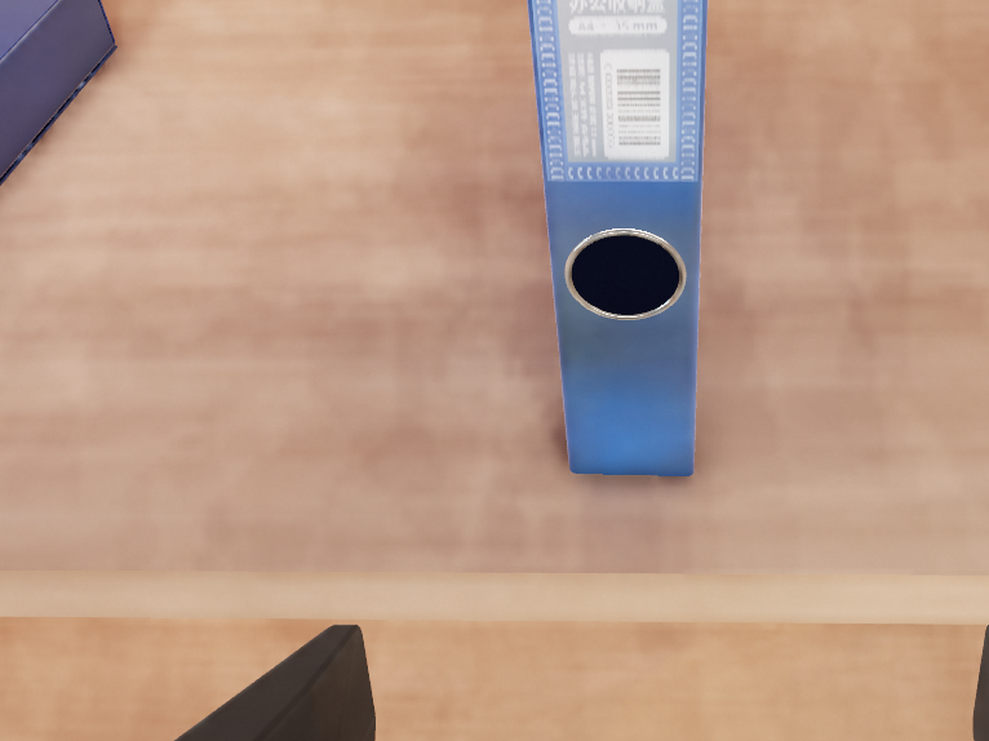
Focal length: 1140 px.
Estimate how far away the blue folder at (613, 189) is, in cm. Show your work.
Real size ≈ 3.6 cm
Edges: (543, 189), (702, 189)
Apparent size = 702 - 543 = 159 px
Distance = focal length · real size / apparent size = 1140 · 3.6 / 159 = 25.8 cm
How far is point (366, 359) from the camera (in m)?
0.374
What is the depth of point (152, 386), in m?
0.370
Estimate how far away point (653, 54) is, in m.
0.236
